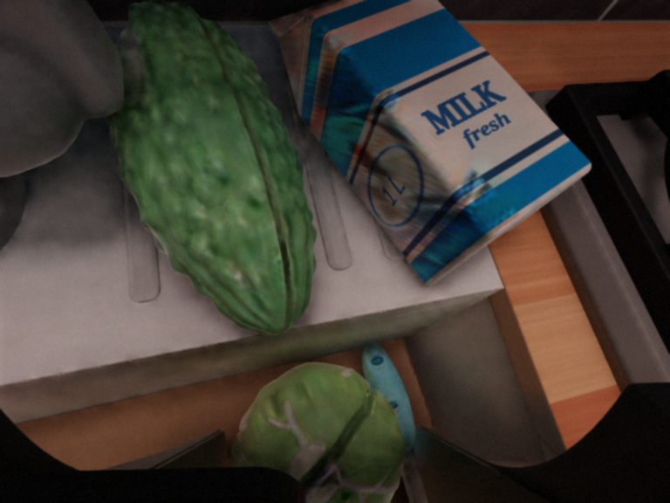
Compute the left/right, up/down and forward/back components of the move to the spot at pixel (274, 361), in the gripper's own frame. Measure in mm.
left 20, up 12 and forward 29
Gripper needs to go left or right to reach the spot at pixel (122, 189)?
left
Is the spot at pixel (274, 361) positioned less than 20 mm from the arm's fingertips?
No
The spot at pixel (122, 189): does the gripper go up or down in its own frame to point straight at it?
up
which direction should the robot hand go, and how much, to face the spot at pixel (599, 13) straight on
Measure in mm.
right 132 and up 151
